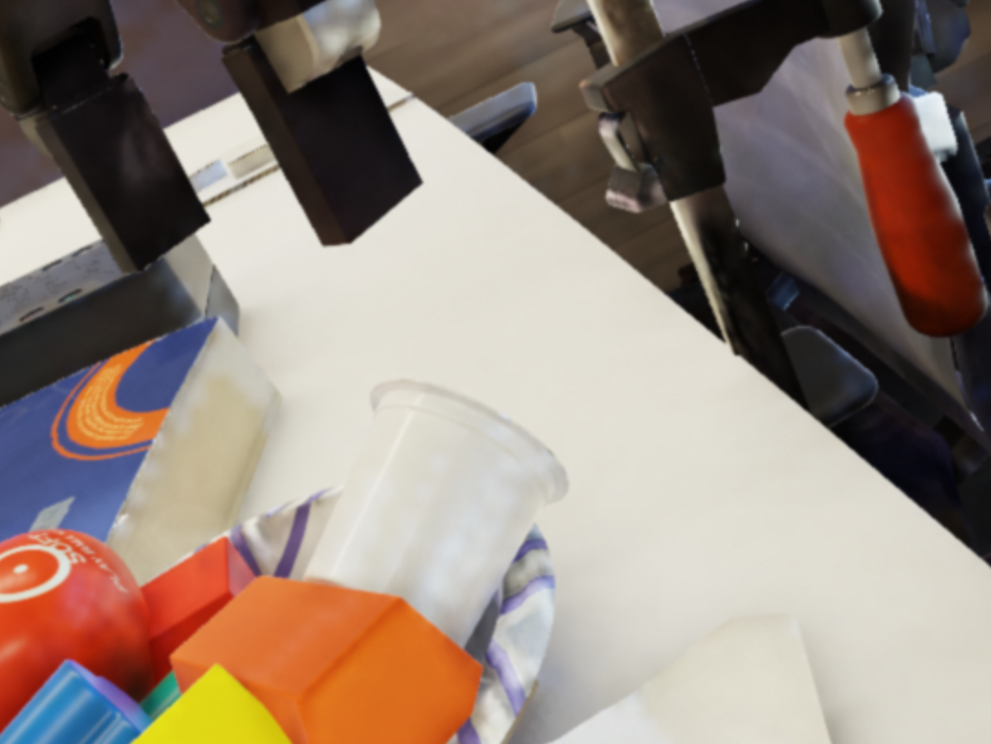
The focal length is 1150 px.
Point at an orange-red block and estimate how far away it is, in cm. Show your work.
Location: (334, 640)
Edges: (289, 740), (373, 592)
Size in pixels = sqrt((373 - 289)^2 + (740 - 592)^2) = 170 px
Real size ≈ 3.0 cm
Distance from the camera = focal length * real size / size in pixels = 1150 * 3.0 / 170 = 20.3 cm
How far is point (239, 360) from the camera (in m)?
0.494
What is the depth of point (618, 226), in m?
2.135
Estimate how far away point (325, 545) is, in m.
0.241
